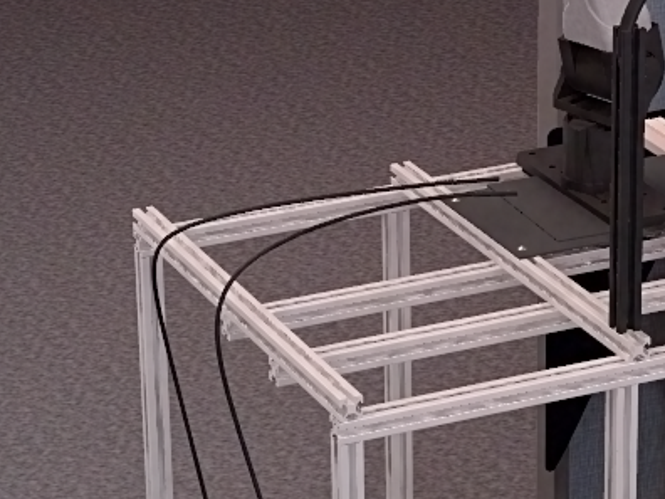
Please report the distance between the lens and the spot at x=99, y=419.
Answer:
4.04 meters
Which is the more faraway one, the spot at x=617, y=190 or the spot at x=212, y=365?
Answer:
the spot at x=212, y=365
How do the spot at x=553, y=24 and the spot at x=88, y=192 compare, which is closer to the camera?
Answer:
the spot at x=553, y=24
What distance separates the spot at x=539, y=264 from the camera?
Answer:
2.79 meters
Depth reading at the spot at x=630, y=227?
Answer:
2.61 meters
